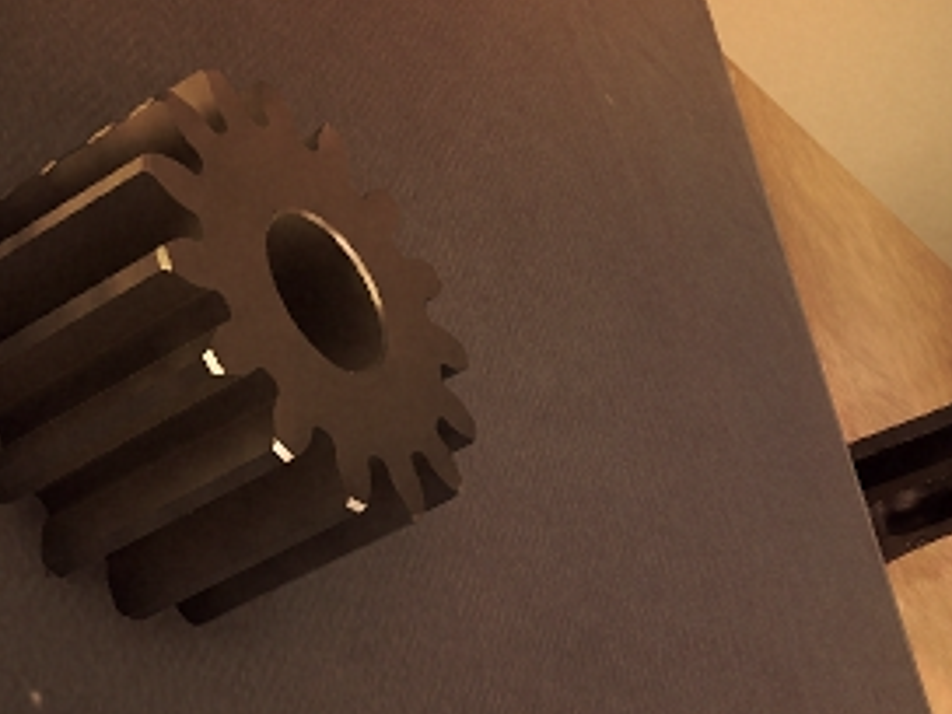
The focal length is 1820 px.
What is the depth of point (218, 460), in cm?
14.3
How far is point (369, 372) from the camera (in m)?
0.157
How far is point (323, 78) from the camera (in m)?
0.229
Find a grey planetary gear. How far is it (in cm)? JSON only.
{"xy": [232, 386], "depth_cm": 14.4}
